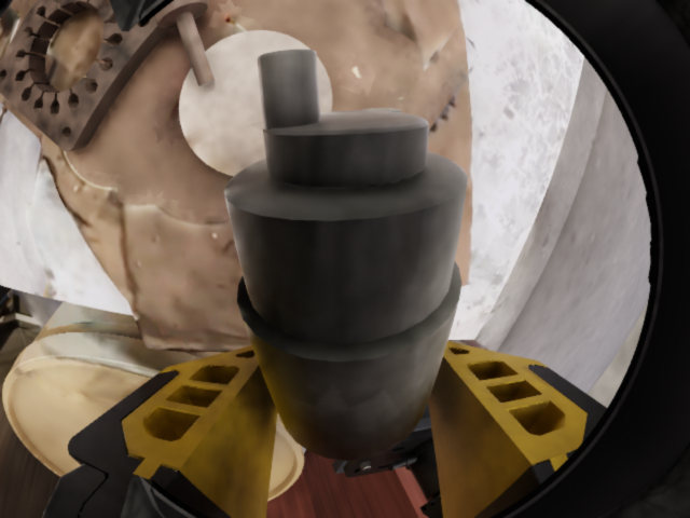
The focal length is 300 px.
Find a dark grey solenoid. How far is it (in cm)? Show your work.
Pixel: (337, 349)
Endpoints: (236, 250), (455, 262)
Apparent span = √((455 - 236)² + (262 - 250)²) = 219 px
Real span ≈ 3.6 cm
Distance from the camera = focal length × real span / apparent span = 300 × 3.6 / 219 = 4.9 cm
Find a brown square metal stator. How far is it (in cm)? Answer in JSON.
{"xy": [86, 103], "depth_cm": 7.8}
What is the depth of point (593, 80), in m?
0.786
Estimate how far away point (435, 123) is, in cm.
14.5
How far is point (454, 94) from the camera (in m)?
0.140
